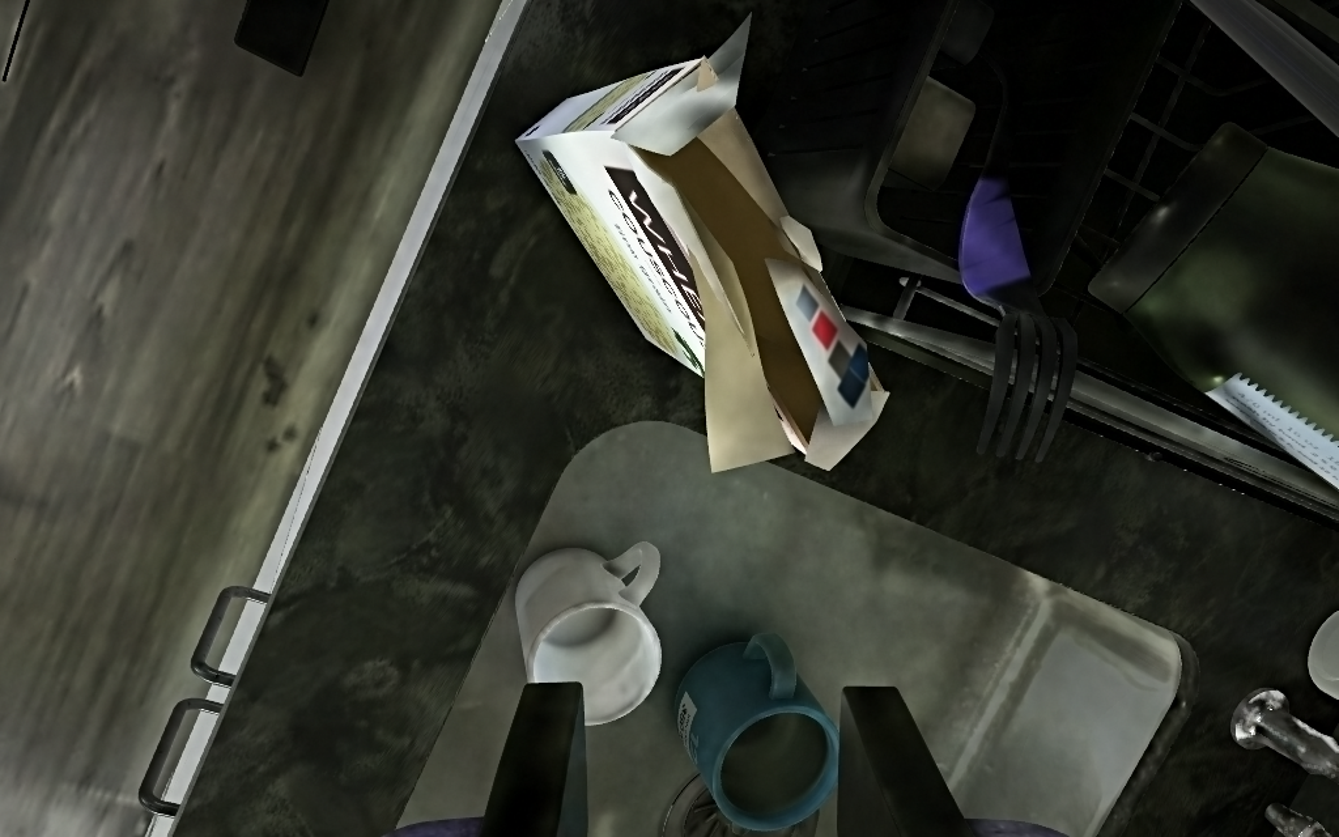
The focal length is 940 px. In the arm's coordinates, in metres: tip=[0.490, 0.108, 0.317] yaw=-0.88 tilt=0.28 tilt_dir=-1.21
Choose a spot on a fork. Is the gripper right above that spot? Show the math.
Fork: pixel (995, 272)
Spot straight below the gripper: (500, 357)
Error right in the image ≈ 0.116 m
Error up in the image ≈ 0.047 m
Image right, in the arm's axes = (cos(yaw), sin(yaw)) = (cos(-0.88), sin(-0.88)) = (0.637, -0.771)
Image up, in the arm's axes = (-sin(yaw), cos(yaw)) = (0.771, 0.637)
Move = error right × image right + error up × image up = 0.116 × (0.637, -0.771) + 0.047 × (0.771, 0.637) = (0.110, -0.059) m
Target = tip + move = (0.490, 0.108) + (0.110, -0.059) = (0.600, 0.049) m
Distance to move = √(0.110² + (-0.059)²) = 0.125 m
Lined up (within 0.02 m)? 0.125 ≥ 0.02, so no
